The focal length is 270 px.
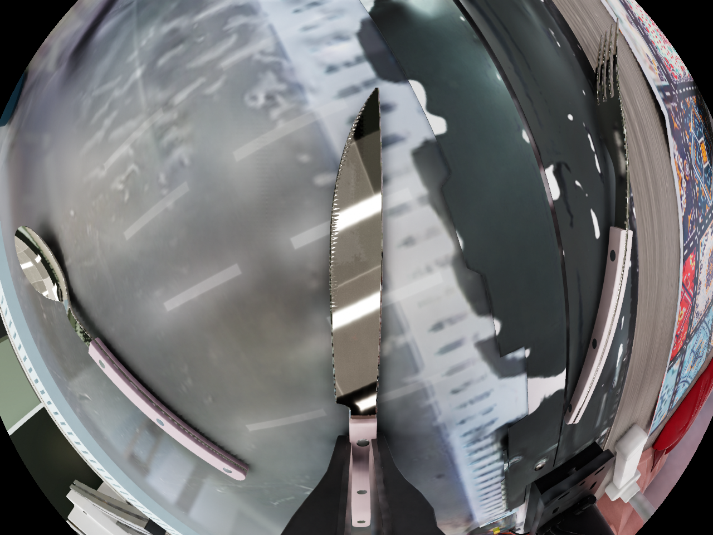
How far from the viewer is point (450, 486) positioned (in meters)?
0.117

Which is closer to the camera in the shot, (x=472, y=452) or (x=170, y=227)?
(x=170, y=227)

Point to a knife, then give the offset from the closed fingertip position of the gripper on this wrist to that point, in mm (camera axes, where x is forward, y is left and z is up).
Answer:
(362, 208), offset (-26, 1, 106)

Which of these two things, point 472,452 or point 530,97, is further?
point 472,452

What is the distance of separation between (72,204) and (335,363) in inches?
6.38

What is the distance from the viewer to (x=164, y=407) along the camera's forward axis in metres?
0.103

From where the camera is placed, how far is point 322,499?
0.208ft

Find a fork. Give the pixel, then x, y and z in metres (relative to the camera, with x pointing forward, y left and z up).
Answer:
[618,236], at (0.075, -0.113, 0.014)

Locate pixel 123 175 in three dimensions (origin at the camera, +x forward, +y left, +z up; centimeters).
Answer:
(8.0, 10.1, 4.0)

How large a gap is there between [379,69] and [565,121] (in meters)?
0.080

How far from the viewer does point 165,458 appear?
120 mm

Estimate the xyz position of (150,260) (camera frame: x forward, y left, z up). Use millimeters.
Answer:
(88, 86, 3)

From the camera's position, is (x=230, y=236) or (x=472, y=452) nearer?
(x=230, y=236)

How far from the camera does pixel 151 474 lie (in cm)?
13.0

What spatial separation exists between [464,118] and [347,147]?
0.041 m

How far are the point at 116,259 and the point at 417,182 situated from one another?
13.3cm

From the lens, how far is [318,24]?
6.8 cm

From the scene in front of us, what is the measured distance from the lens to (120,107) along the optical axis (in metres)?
0.072

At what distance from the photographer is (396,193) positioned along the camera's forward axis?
0.082 metres

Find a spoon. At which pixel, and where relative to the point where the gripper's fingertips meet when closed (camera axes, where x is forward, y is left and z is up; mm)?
(168, 424), offset (-8, 101, 6)
